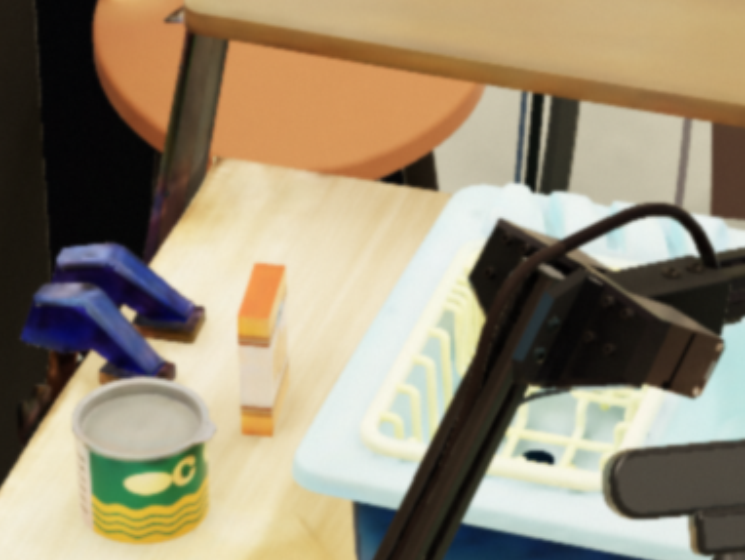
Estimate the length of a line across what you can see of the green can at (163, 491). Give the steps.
Actual span: about 6.4 cm
Endpoints: (78, 490), (210, 493)
Span in pixels = sqrt((210 - 78)^2 + (493 - 490)^2) = 132 px
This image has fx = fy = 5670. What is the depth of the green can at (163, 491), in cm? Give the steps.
Depth = focal length * actual span / span in pixels = 5670 * 6.4 / 132 = 274.9 cm
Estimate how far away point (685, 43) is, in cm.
292.4
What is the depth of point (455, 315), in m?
2.747
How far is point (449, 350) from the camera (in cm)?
273.2
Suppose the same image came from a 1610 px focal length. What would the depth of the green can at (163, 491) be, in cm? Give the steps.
Depth = focal length * actual span / span in pixels = 1610 * 6.4 / 132 = 78.1 cm
